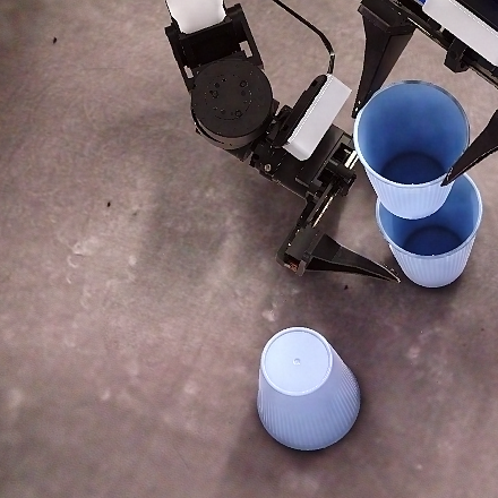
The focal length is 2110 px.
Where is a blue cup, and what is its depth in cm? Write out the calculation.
Position in the image: (420, 151)
Edge pixels: (365, 171), (468, 120)
Apparent span = sqrt((468 - 365)^2 + (171 - 120)^2) = 115 px
Actual span ≈ 8.3 cm
Distance from the camera = focal length * actual span / apparent span = 2110 * 8.3 / 115 = 152.3 cm
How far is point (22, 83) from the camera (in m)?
1.81
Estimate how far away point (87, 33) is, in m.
1.83
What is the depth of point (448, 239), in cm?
173.9
